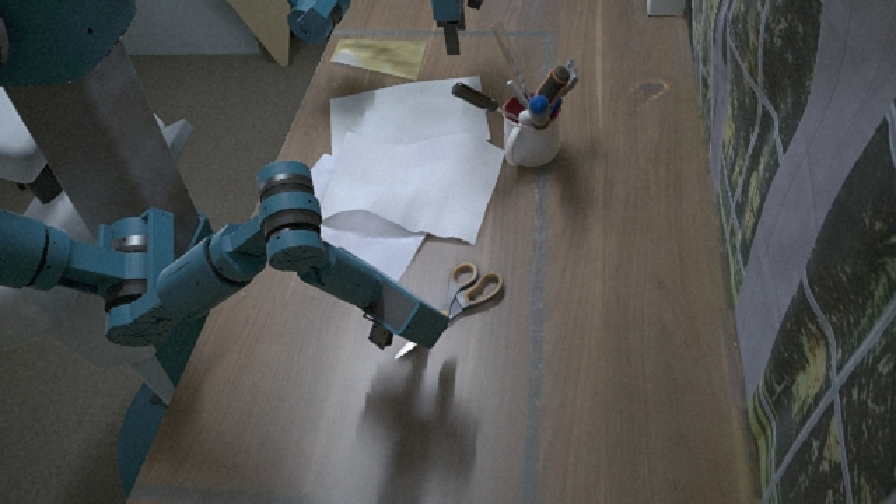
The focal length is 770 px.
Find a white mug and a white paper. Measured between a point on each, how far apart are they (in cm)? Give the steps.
White mug: pixel (539, 149), depth: about 125.6 cm
White paper: pixel (441, 200), depth: about 123.7 cm
Difference in the image plane: about 18.1 cm
Depth difference = 125.6 - 123.7 = 1.9 cm
Straight-line distance = sqrt(difference in the image plane^2 + depth difference^2) = sqrt(18.1^2 + 1.9^2) = 18.2 cm
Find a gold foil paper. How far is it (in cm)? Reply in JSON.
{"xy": [371, 55], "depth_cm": 156.4}
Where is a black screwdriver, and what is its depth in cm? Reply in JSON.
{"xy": [464, 90], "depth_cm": 115.5}
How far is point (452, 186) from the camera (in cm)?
125.3
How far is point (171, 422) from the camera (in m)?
1.003
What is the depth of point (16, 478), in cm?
195.0
